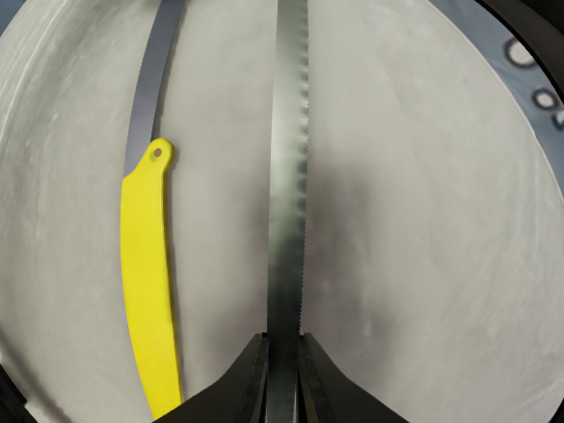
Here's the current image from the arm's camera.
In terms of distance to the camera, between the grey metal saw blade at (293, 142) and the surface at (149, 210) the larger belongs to the surface at (149, 210).
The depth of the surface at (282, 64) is 3 in.
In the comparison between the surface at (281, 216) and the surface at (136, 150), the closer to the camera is the surface at (281, 216).
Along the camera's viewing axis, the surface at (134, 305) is 4 in out.
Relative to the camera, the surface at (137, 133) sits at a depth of 4 in.
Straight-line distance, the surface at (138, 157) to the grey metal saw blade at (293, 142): 3 in.
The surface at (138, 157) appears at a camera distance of 4 in.
